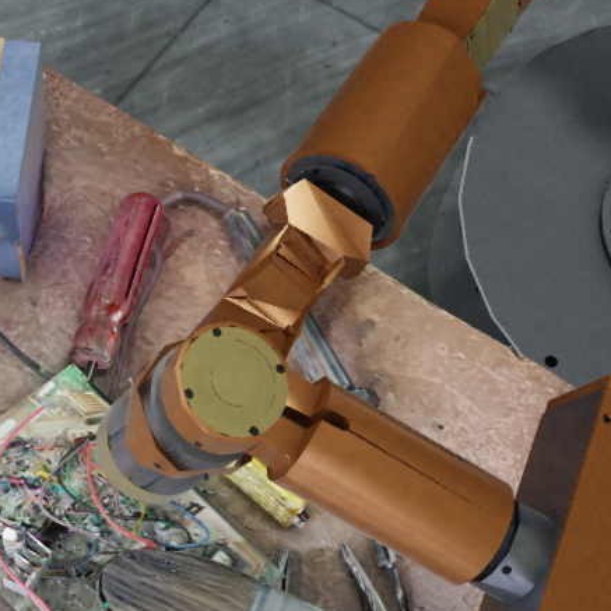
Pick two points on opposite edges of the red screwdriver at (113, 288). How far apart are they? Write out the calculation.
Physical size ≈ 10.9 cm
Edges: (84, 367), (150, 193)
Apparent size = √((150 − 84)² + (367 − 193)²) = 186 px
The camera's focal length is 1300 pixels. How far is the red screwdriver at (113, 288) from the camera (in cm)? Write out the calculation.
Depth = focal length × physical size / apparent size = 1300 × 10.9 / 186 = 76.2 cm
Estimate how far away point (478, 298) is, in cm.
128.1
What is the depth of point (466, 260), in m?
1.293
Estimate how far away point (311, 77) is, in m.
1.818
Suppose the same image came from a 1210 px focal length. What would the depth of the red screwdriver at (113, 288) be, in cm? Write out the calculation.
Depth = focal length × physical size / apparent size = 1210 × 10.9 / 186 = 70.9 cm
